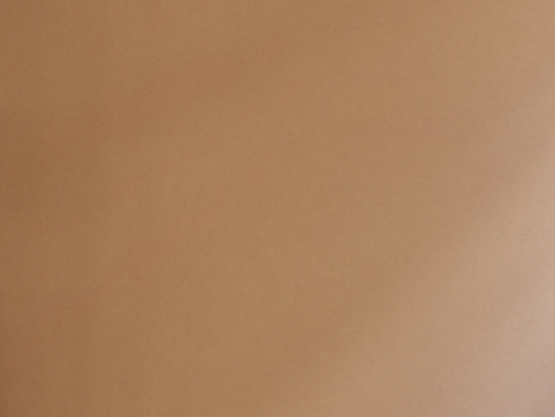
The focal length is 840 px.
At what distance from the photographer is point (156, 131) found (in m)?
0.023

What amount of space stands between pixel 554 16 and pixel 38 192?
0.096 feet

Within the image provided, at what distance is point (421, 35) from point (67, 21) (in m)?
0.016

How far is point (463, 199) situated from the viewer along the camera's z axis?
0.038m

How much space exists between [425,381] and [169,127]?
0.070 feet

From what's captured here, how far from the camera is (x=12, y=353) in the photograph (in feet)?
0.071

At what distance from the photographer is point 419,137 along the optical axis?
34 millimetres

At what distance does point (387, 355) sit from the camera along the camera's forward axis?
0.118 ft

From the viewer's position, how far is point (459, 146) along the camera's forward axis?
1.44 inches

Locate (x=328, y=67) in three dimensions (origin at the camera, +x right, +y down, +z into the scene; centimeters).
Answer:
(0.2, -0.5, 2.8)

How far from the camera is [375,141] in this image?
0.103 ft

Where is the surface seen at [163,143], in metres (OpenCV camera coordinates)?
(-0.003, -0.002, 0.024)

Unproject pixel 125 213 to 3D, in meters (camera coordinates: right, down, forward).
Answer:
(-0.004, 0.000, 0.023)

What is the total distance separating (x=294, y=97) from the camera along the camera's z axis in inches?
1.07

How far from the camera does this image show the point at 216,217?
0.026m
